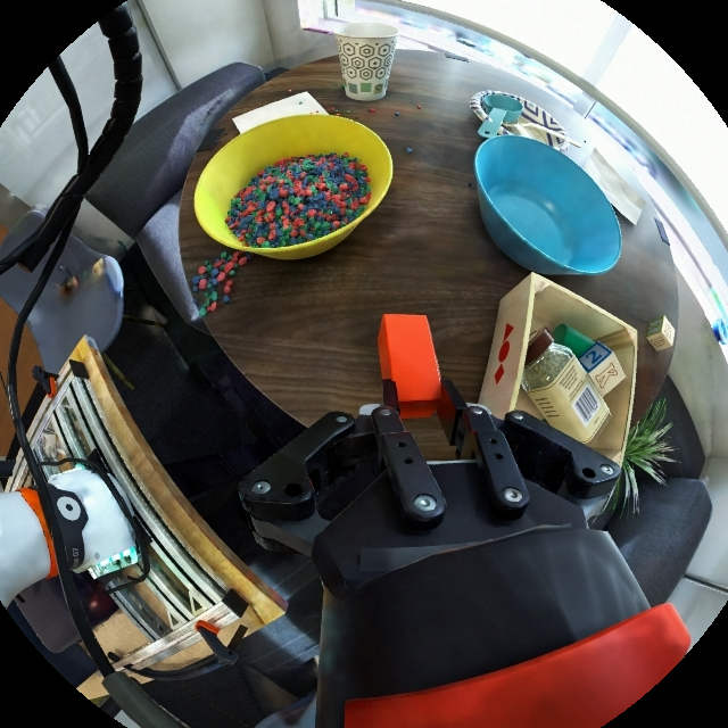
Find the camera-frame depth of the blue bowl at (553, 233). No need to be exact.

roughly 0.28 meters

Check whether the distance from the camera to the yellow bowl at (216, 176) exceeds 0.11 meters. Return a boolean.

true

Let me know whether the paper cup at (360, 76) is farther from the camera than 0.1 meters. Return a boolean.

true

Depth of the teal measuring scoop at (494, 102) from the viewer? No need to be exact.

roughly 0.29 meters

